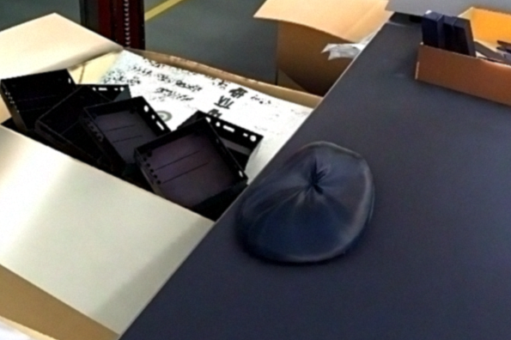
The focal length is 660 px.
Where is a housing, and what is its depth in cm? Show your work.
Pixel: (204, 170)
Opposite edges: (151, 187), (228, 150)
Span in the image = √((228 − 151)² + (187 − 150)²) = 85 px
Real span ≈ 11.1 cm
Distance = focal length × real span / span in the image = 660 × 11.1 / 85 = 86.2 cm
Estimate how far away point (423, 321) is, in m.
0.525
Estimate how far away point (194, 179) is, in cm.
85.2
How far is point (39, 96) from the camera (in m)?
1.019
